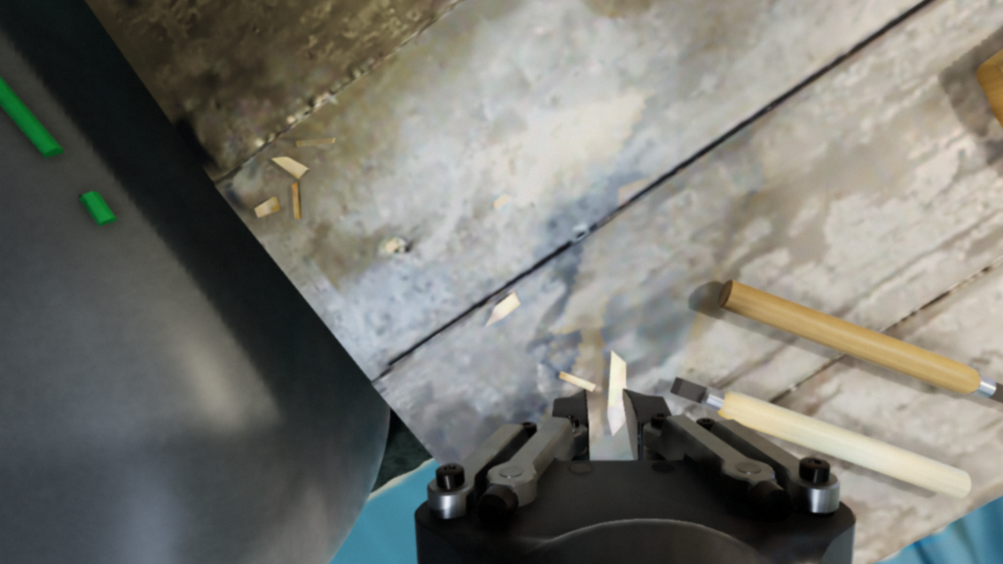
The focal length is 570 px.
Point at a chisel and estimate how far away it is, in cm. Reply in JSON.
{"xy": [854, 442], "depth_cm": 22.7}
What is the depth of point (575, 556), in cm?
8.8
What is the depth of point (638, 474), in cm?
13.6
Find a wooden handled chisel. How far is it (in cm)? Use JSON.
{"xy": [858, 347], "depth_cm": 22.0}
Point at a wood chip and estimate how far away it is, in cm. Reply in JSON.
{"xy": [614, 397], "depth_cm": 23.6}
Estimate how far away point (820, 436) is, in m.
0.226
